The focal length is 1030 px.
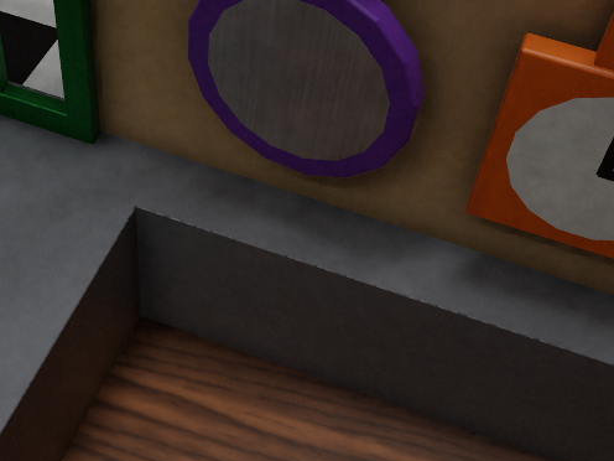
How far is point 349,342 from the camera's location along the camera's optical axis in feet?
0.960

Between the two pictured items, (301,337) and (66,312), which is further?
(301,337)

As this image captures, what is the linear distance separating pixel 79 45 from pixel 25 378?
0.086 meters

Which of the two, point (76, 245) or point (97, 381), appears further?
point (97, 381)

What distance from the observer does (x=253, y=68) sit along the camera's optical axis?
0.791 ft

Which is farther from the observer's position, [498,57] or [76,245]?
[76,245]

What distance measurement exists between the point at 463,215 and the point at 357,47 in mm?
67

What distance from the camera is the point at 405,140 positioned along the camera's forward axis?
9.33 inches

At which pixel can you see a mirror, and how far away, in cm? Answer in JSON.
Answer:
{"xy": [329, 113], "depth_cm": 24.1}

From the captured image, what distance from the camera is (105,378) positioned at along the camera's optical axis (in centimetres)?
30.3

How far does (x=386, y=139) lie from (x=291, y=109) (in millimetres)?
24

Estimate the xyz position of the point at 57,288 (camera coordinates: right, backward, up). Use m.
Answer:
(-0.064, -0.259, -0.015)

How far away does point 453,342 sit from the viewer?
277 mm

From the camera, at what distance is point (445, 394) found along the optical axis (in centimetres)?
29.6

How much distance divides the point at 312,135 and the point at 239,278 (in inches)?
2.24

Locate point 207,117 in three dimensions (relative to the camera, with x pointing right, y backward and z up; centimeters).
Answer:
(-2.7, -27.6, 3.1)

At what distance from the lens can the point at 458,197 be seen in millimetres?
268

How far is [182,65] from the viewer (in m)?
0.265
